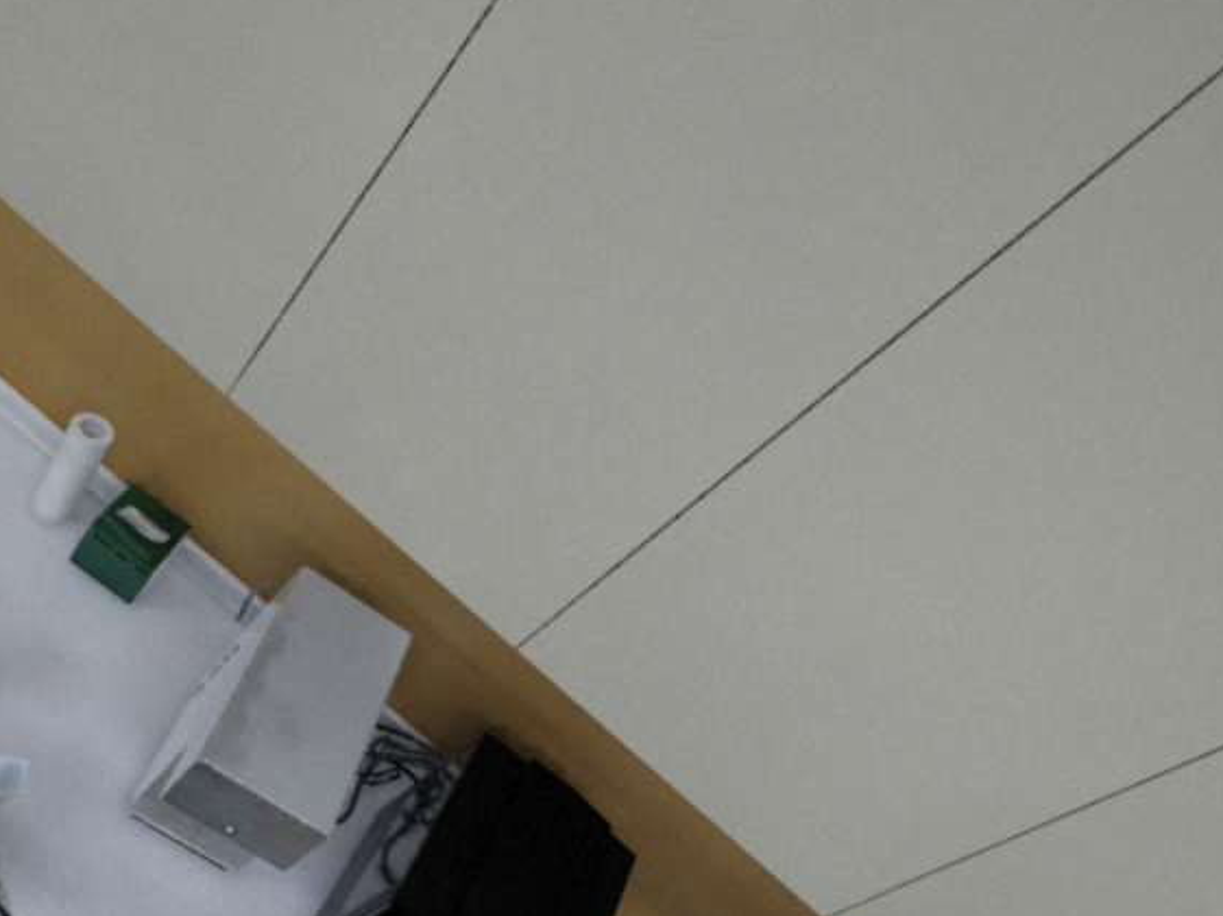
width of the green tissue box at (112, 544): 0.4 feet
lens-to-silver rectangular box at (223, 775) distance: 4.2 feet
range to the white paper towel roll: 5.6 feet
